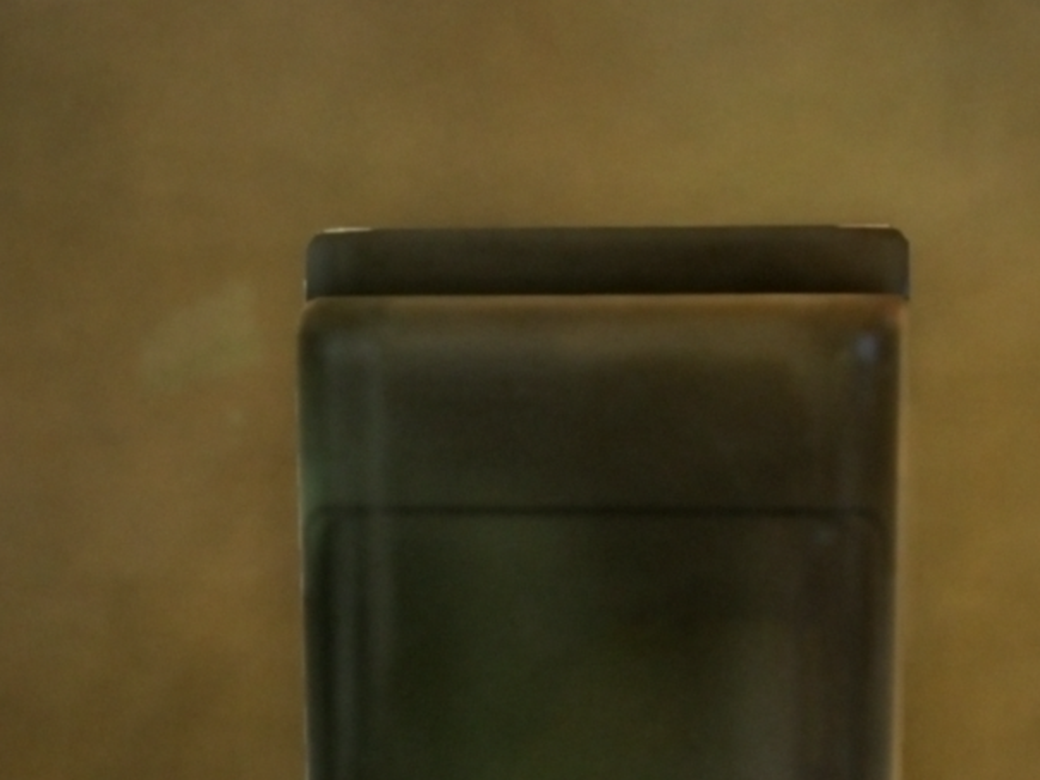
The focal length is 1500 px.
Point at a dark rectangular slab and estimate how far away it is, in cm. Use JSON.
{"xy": [702, 485], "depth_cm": 11.7}
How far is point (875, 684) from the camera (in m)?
0.121
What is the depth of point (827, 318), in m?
0.116
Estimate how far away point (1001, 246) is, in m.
0.191
